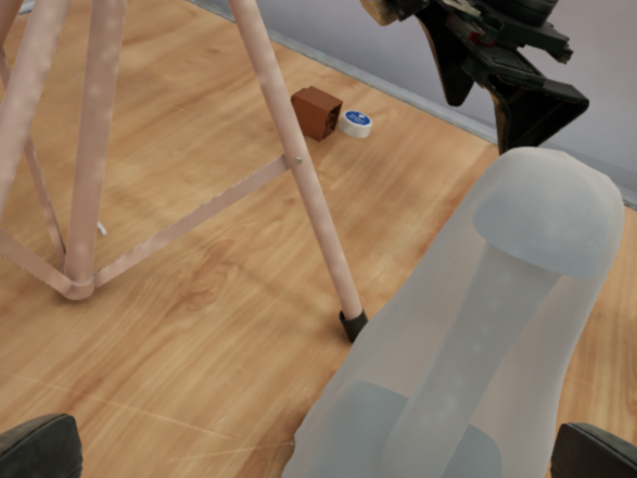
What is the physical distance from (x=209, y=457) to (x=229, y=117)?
1.197 feet

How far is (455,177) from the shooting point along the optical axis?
717mm

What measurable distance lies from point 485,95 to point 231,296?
1.668ft

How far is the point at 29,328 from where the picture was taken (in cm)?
43.4

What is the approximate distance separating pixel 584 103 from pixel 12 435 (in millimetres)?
486

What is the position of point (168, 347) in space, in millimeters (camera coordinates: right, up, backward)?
(-89, -64, -452)

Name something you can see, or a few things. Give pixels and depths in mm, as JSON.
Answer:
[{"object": "brown block", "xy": [320, 121], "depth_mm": 686}, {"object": "translucent grey-blue container", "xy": [451, 366], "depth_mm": 305}, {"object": "pink stand", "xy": [24, 74], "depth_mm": 289}]

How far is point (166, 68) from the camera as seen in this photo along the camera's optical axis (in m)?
0.727

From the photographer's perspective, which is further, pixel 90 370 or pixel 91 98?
pixel 90 370

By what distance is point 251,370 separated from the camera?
1.496ft

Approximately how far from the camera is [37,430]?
129mm

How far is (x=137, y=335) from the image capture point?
0.453 meters

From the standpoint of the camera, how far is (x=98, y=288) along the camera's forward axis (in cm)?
47.4

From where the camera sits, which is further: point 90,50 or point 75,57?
point 75,57

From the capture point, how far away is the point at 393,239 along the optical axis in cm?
60.7

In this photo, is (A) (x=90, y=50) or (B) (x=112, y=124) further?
(B) (x=112, y=124)

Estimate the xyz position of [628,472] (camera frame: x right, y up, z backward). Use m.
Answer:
(0.046, -0.035, -0.113)

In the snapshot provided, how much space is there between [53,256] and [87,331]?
0.068m
